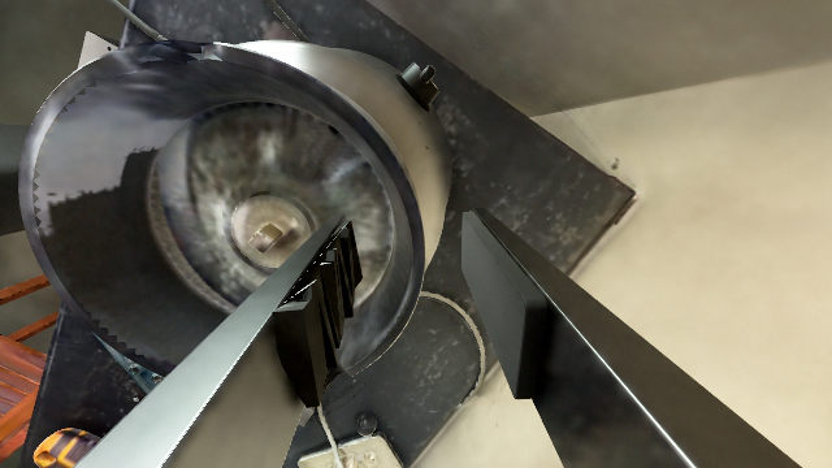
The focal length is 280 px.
Which side of the fingers is the surface at (245, 284) on, and how far over?

left: 69 mm

If the gripper were to line up with the surface at (141, 98), would it shift left or right?

left

Needed: the hand-frame displacement taking the fingertips to the surface at (92, 165).

left: 92 mm / up: 23 mm / forward: 7 mm

Along the approach direction, how far must the gripper still advance to reach the surface at (245, 284)?

25 mm

